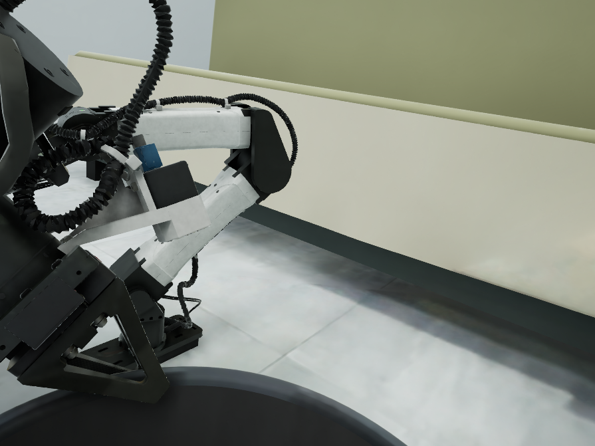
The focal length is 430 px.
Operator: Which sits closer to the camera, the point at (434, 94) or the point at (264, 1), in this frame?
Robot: Should be the point at (434, 94).
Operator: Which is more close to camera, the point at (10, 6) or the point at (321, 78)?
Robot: The point at (10, 6), it seems.
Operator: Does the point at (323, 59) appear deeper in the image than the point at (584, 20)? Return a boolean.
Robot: true
